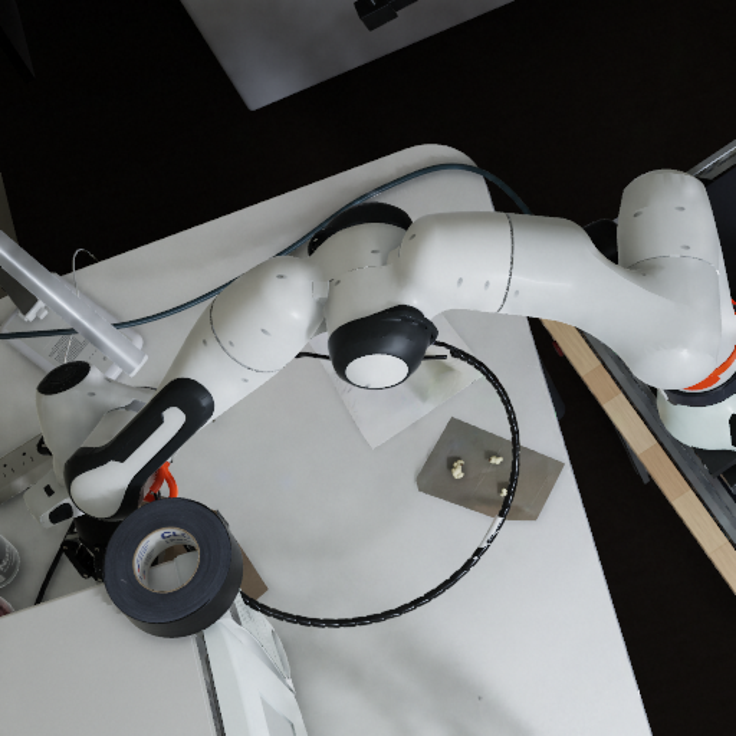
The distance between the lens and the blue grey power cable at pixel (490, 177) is 3.51 metres.
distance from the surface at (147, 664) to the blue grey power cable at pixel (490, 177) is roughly 0.85 metres
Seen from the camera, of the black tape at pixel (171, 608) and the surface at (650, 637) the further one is the surface at (650, 637).
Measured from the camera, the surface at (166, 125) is 4.57 metres away.
